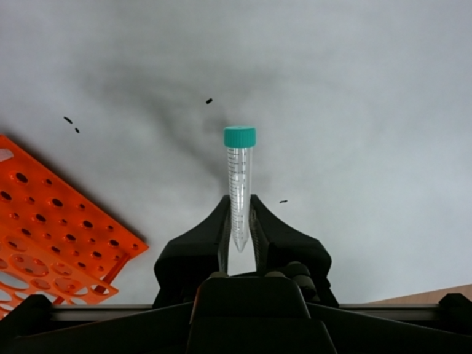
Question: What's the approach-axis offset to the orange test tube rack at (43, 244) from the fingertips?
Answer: Around 2.0 cm

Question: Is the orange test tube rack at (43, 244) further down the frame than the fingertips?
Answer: Yes

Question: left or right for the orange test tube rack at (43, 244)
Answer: Left

